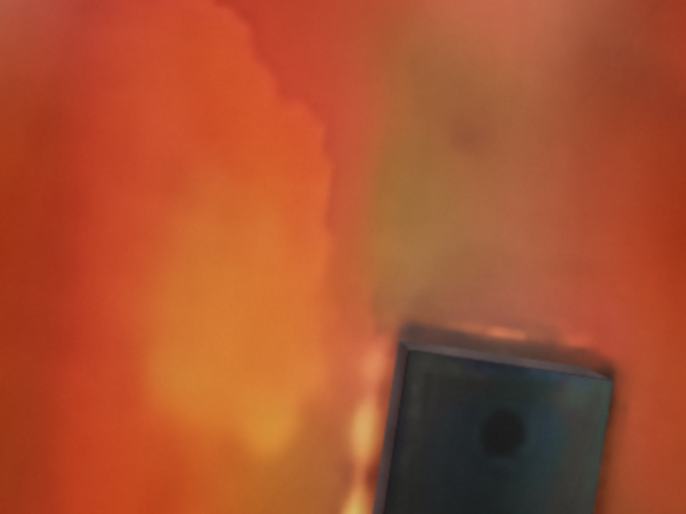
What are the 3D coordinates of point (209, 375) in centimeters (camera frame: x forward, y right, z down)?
(21.0, -2.1, 1.9)

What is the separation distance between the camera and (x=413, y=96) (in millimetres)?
210

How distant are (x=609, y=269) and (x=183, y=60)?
2.97 inches

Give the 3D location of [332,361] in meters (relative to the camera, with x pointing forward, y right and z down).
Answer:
(0.210, -0.002, 0.017)

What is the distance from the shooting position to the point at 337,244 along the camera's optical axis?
210 mm

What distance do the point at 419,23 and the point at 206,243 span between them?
0.159ft

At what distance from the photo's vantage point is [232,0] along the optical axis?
20.8cm

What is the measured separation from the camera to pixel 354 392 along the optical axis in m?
0.211

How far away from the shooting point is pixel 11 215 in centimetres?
20.8

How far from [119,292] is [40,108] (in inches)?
1.25

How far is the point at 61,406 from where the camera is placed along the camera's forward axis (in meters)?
0.209

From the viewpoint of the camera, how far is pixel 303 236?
210 millimetres

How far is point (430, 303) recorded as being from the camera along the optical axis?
21.1 cm

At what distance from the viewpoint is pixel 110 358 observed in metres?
0.209

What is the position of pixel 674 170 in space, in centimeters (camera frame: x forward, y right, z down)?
(21.2, 5.3, -1.4)

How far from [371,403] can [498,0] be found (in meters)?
0.067

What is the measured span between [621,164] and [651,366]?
33 mm

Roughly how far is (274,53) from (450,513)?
76mm
